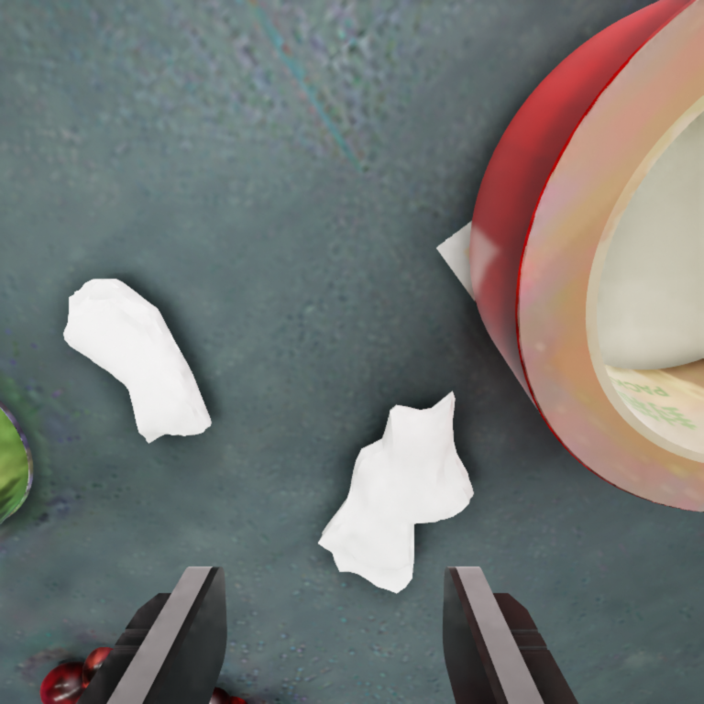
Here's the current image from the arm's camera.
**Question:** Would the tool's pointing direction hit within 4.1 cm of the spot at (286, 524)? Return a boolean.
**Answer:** True

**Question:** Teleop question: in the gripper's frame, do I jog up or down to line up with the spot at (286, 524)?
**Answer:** Down.

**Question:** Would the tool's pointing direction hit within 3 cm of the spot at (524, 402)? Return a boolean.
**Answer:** False

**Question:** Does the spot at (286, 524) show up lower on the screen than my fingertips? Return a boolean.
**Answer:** False.

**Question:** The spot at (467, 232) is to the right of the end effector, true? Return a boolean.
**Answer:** True

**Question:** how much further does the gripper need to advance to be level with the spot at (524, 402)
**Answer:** Approx. 5.5 cm.

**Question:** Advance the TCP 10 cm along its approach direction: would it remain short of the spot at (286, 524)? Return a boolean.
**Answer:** False

